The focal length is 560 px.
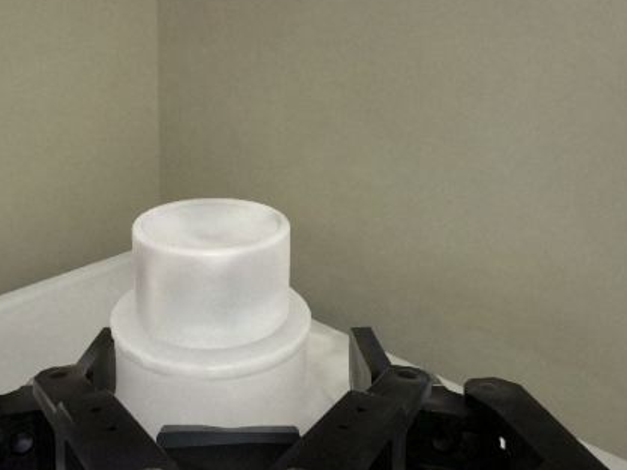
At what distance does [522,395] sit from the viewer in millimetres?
142

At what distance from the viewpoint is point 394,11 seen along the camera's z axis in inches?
25.84

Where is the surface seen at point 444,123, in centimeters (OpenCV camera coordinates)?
(15.0, -13.2, 66.2)

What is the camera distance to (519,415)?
5.22 inches

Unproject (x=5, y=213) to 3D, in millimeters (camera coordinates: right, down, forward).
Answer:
(-459, -30, 784)

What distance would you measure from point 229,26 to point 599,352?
63.5cm

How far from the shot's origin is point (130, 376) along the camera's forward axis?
0.152 metres

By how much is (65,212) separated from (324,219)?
16.59 inches

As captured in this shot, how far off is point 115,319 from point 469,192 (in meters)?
0.565

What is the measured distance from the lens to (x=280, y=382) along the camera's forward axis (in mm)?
156

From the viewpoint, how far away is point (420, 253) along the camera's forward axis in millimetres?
730

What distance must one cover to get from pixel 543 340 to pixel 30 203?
71.9cm

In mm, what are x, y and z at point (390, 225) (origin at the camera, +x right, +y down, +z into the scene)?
(96, -14, 745)

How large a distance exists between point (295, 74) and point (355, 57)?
0.332ft

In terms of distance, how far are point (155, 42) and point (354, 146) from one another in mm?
431

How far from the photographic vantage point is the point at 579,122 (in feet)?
1.902

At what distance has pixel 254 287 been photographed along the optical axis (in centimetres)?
14.8

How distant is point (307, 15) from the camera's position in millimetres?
729
